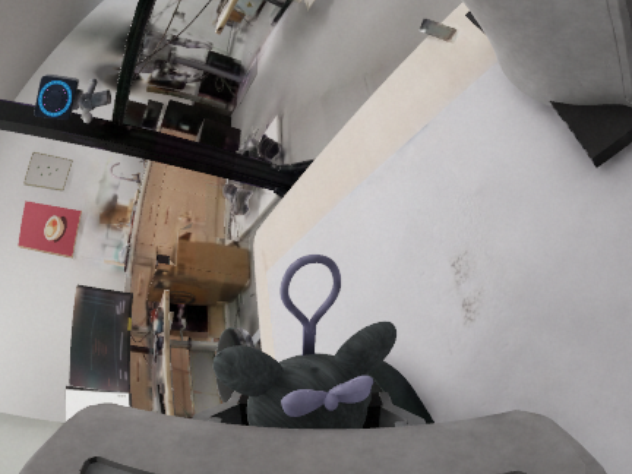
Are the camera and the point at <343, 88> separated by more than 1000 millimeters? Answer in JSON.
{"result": true}
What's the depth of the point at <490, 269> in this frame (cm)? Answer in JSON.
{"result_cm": 19.1}
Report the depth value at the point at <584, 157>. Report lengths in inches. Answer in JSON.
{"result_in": 5.6}
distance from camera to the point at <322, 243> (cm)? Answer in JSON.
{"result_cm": 36.3}
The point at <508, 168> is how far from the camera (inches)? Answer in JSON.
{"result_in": 7.4}
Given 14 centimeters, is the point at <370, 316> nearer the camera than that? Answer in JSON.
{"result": false}
